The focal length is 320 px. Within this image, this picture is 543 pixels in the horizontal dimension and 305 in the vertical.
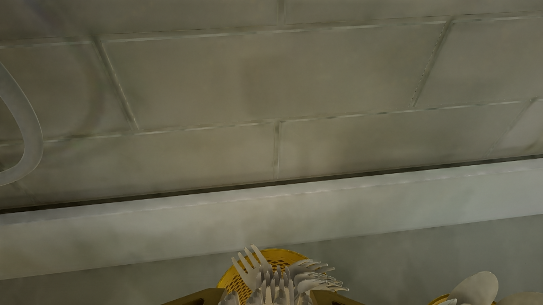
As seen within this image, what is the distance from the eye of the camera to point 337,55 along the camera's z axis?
20.3 centimetres

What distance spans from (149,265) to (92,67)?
9.58 inches

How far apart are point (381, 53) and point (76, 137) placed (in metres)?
0.218

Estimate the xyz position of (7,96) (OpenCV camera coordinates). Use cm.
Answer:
(-11.3, -2.4, 13.5)

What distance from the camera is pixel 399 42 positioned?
20.1 cm

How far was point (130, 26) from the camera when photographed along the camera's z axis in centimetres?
17.1

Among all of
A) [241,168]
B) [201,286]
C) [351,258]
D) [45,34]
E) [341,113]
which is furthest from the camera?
[351,258]

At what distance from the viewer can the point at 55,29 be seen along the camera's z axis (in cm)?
16.7

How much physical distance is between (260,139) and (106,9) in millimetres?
133

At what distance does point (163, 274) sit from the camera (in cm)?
34.5

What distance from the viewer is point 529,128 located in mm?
289

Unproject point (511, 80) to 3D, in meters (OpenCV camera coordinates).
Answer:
(0.181, -0.054, 0.240)

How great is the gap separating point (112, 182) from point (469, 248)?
1.272ft

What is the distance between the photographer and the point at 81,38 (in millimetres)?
174

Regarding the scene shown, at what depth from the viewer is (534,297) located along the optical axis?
20.6 cm

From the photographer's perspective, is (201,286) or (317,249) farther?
(317,249)

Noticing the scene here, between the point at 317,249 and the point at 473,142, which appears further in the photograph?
the point at 317,249
